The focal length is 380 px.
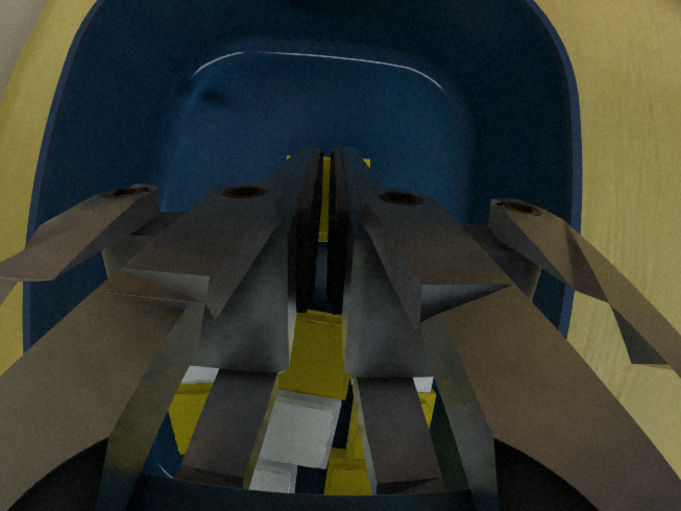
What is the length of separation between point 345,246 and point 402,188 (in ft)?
0.298

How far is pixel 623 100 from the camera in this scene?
0.156 meters

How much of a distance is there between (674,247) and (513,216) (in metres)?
0.202

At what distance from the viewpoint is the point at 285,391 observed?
134 millimetres

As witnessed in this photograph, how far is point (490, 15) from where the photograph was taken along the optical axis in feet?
0.350

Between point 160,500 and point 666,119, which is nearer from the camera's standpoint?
point 160,500

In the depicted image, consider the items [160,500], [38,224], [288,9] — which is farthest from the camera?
[288,9]

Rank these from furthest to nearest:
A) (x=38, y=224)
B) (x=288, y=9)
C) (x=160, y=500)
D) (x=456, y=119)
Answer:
(x=456, y=119) → (x=288, y=9) → (x=38, y=224) → (x=160, y=500)

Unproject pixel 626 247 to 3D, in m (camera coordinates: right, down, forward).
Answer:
(0.147, -0.004, 0.154)

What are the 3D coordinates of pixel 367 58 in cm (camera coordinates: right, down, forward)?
(1.2, -8.4, 14.6)

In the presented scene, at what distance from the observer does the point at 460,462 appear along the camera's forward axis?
0.120m

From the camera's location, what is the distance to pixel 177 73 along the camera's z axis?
13.8 cm

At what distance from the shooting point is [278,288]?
0.161 ft

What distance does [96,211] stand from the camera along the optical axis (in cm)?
4.0

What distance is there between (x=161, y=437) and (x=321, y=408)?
7.8 centimetres

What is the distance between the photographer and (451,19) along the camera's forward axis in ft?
0.388

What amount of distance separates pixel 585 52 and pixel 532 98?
0.102m

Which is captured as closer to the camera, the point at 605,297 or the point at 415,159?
the point at 605,297

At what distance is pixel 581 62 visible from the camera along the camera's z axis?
155mm

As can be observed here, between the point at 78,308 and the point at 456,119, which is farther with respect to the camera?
the point at 456,119

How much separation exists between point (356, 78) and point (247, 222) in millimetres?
131

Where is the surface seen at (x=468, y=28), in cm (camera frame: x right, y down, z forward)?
(4.9, -8.5, 11.8)

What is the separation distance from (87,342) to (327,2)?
0.474 feet
